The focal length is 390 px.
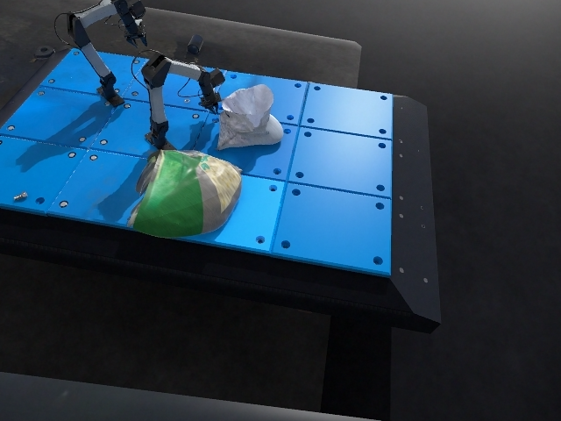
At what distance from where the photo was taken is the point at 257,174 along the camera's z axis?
6.143ft

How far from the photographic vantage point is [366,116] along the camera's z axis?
2153 mm

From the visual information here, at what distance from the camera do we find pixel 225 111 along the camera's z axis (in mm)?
1942

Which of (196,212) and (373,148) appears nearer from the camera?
(196,212)

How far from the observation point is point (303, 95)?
224.2cm

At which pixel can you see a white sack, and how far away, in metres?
(252,124), 1.895 metres

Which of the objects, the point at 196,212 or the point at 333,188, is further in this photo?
the point at 333,188

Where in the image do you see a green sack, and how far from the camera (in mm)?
(195,178), 1593 mm

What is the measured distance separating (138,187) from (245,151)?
576 millimetres

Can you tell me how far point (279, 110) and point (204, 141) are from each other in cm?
46.4

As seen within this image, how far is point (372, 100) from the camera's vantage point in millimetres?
2236

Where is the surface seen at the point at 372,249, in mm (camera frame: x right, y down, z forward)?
(392, 165, 1646)

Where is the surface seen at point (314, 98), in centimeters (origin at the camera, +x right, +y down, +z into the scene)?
(19.3, -64.0, 222.6)

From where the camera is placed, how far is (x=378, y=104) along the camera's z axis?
221.5 cm

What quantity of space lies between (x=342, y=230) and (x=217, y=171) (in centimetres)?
60.0

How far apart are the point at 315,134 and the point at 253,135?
339mm

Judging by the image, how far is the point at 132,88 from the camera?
222.3cm

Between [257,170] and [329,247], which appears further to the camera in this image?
[257,170]

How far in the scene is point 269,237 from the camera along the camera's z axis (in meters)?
1.663
